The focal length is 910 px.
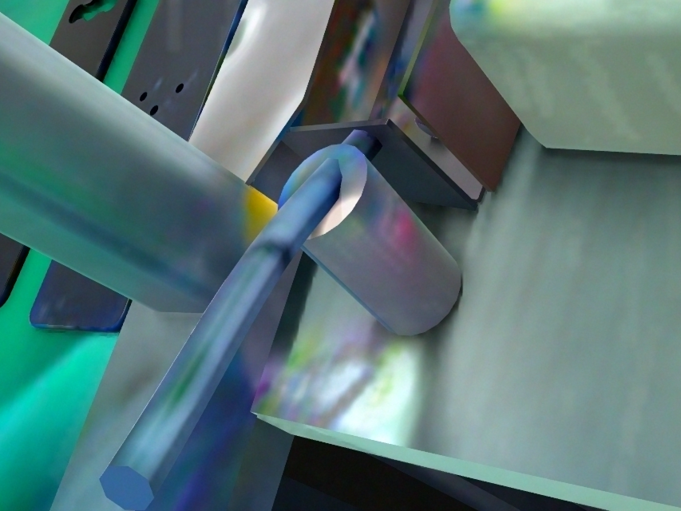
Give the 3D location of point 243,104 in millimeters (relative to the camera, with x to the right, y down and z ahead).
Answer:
(-35, -54, 328)

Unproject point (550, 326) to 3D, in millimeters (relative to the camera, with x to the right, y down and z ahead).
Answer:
(60, 20, 261)

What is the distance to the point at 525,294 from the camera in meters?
0.271

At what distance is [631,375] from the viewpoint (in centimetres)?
23.9

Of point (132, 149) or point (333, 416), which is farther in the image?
point (333, 416)

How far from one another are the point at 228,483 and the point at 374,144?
12.9 centimetres

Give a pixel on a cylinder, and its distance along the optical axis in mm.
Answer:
(413, 266), 267 mm

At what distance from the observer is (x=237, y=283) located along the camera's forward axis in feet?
0.648

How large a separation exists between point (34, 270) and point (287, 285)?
0.162 meters

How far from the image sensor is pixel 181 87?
1.385 ft

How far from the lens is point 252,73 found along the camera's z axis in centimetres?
33.3

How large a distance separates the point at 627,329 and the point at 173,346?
0.150m

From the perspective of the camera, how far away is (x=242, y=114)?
32.6 centimetres

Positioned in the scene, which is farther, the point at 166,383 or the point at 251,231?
the point at 251,231

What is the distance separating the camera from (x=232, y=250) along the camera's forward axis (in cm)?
29.9

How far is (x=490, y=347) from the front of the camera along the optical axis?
270 mm

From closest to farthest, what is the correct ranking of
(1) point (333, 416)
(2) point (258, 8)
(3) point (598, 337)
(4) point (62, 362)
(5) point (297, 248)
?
(5) point (297, 248) → (3) point (598, 337) → (1) point (333, 416) → (2) point (258, 8) → (4) point (62, 362)

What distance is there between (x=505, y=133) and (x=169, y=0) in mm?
239
